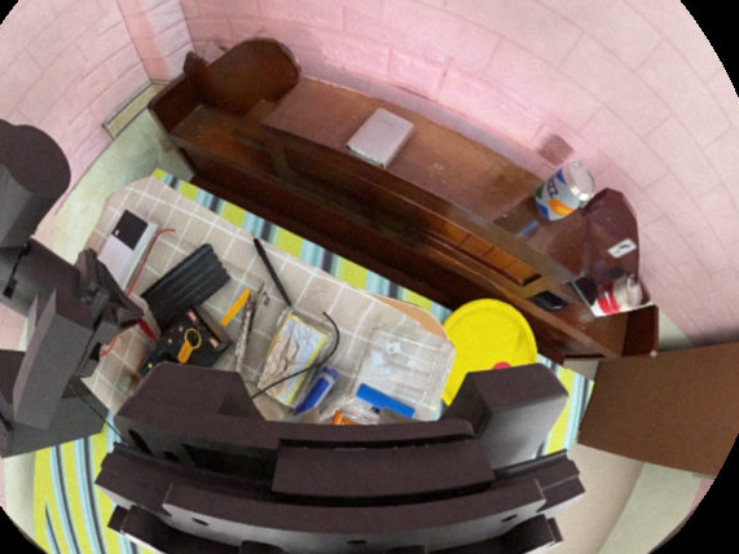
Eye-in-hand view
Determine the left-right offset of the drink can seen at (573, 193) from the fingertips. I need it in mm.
307 millimetres to the right.
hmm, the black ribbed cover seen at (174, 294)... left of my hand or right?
Left.
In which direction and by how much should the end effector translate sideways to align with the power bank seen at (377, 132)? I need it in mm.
41 millimetres to the right.
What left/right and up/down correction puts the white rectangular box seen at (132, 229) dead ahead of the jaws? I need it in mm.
305 millimetres to the left, then 53 millimetres up.
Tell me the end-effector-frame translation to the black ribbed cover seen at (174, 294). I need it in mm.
231 millimetres to the left, then 31 millimetres down, then 194 millimetres forward.
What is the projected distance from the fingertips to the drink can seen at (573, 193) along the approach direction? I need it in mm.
Approximately 216 millimetres.
